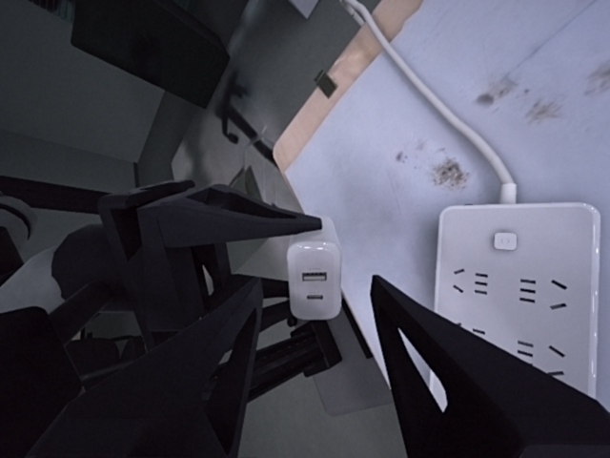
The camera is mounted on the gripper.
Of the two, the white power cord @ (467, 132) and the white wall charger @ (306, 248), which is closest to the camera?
The white wall charger.
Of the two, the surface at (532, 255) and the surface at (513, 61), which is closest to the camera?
The surface at (532, 255).
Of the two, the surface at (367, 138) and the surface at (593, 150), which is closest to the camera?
The surface at (593, 150).
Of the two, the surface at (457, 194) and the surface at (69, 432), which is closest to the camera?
The surface at (69, 432).
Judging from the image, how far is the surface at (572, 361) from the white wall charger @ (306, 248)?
~18.0cm.
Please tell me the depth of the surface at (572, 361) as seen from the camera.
~14.0cm.
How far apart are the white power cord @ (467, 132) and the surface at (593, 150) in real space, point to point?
~7.9cm.
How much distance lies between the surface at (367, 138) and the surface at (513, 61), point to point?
~13.7cm.
